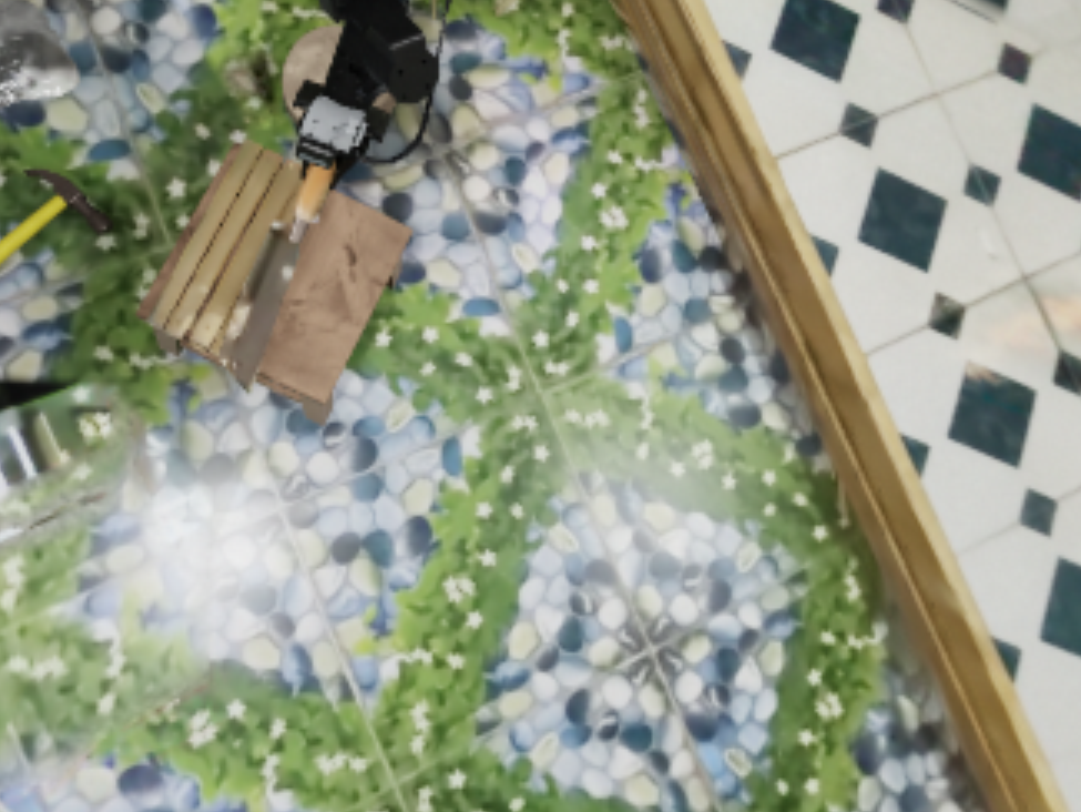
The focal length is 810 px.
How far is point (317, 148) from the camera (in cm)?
81.5
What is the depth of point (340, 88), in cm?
84.8
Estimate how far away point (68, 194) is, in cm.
116.8
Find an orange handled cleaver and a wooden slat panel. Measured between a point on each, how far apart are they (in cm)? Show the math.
Orange handled cleaver: pixel (254, 341), depth ≈ 93.1 cm
Wooden slat panel: pixel (277, 194), depth ≈ 96.8 cm
Offset in the image plane ≈ 17.6 cm
Depth offset = 96.8 - 93.1 = 3.7 cm
Straight-line distance = √(offset in the image plane² + depth offset²) = √(17.6² + 3.7²) = 18.0 cm
